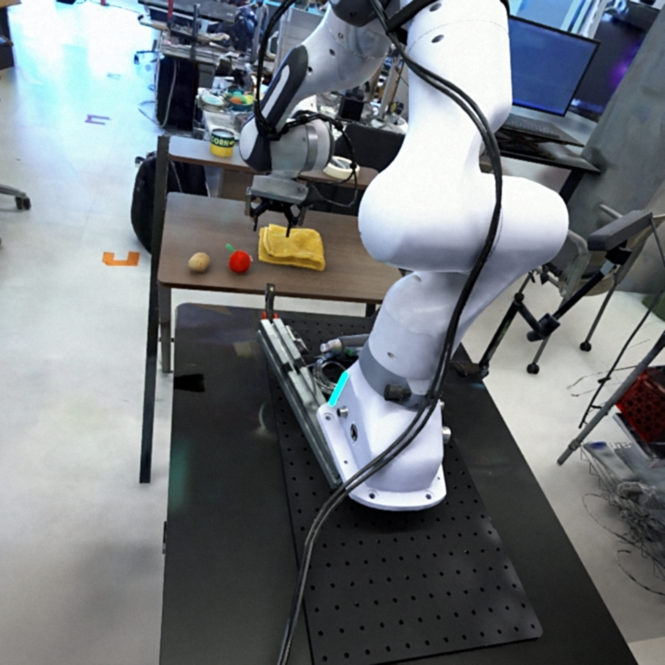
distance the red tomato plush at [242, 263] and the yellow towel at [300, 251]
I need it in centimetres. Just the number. 19.1
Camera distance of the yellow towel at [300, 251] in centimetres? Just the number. 131.5
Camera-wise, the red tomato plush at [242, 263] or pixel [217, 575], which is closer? pixel [217, 575]
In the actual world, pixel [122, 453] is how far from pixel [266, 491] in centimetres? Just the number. 103.7
